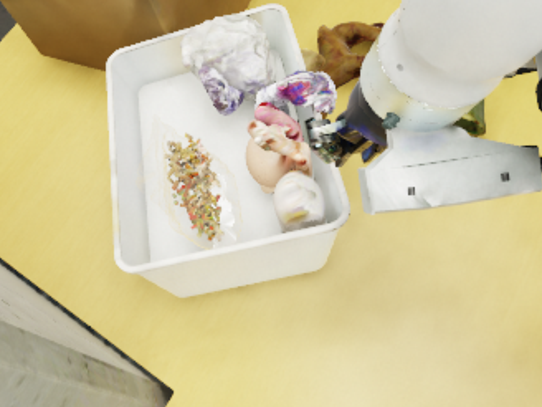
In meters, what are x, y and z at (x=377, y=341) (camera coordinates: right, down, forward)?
(0.129, 0.178, 0.725)

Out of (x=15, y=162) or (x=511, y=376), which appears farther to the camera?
(x=15, y=162)

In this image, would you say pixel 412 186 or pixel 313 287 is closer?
pixel 412 186

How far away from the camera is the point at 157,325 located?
0.760 m

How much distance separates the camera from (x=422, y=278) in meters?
0.753

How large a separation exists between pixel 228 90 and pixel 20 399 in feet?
1.576

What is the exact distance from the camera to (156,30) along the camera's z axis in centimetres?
78.1

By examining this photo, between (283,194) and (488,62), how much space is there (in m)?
0.336

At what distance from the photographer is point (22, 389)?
0.407 meters

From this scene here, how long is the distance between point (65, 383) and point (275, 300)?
0.353 metres

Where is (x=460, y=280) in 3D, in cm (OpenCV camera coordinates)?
(23.8, 9.8, 74.8)

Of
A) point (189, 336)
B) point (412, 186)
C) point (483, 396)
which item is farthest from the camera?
point (189, 336)

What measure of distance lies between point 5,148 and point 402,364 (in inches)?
31.05

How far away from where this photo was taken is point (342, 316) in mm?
742

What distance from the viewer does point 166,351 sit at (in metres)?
0.743

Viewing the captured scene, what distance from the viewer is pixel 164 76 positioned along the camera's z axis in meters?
0.848

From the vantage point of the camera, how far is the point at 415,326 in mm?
728
